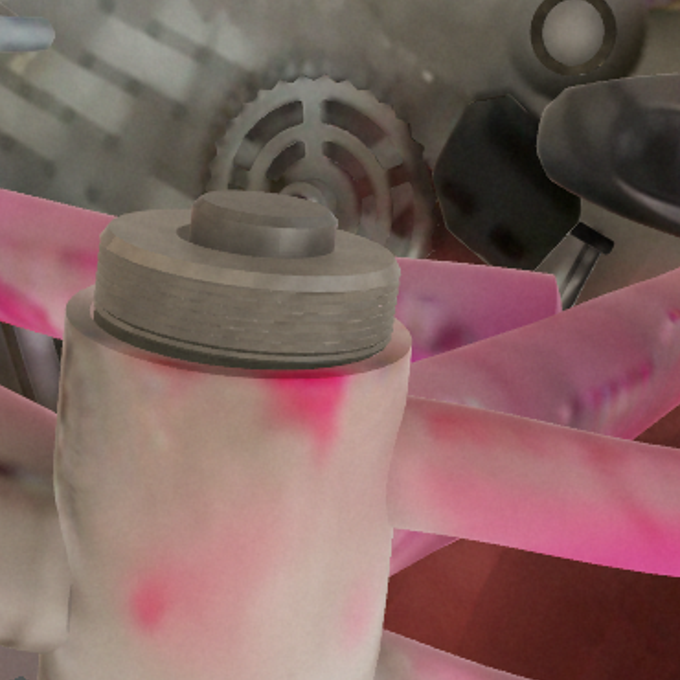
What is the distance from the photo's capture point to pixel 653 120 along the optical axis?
0.623m

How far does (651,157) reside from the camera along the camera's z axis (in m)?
0.625

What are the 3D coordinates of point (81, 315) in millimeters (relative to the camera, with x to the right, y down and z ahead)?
(-28, -3, 160)

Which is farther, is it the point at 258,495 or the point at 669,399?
the point at 669,399

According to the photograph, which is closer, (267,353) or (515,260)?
(267,353)

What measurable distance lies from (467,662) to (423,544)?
22 mm

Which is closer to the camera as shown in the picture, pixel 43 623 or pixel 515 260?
pixel 43 623

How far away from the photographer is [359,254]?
0.538ft

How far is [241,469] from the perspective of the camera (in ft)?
0.489

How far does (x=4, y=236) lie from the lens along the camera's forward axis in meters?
0.288

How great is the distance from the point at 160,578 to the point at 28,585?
0.67 inches

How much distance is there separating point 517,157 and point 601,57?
6.6cm

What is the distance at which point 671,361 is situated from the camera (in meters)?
0.276

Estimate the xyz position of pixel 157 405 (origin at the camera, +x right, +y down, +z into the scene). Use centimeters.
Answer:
(-1.8, 0.7, 14.8)

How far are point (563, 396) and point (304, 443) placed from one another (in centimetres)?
9.1

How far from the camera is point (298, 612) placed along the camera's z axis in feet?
0.513

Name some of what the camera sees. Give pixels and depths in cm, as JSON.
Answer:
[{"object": "dark lock ring", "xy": [537, 17], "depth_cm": 74.8}, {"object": "bicycle crankset", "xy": [304, 175], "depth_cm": 82.1}, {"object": "grey crank axle", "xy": [214, 210], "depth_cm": 15.8}]

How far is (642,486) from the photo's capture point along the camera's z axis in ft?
0.535
